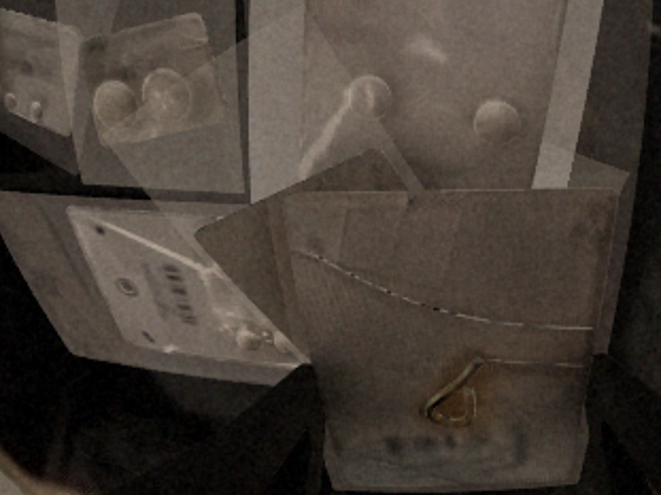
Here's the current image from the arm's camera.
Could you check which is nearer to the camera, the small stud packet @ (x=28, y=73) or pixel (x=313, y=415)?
pixel (x=313, y=415)

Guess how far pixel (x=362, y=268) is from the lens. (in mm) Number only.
95

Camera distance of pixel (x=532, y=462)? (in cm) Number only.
11.6

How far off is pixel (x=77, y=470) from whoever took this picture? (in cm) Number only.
17.6

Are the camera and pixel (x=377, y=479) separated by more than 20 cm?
No

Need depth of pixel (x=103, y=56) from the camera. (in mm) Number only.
122

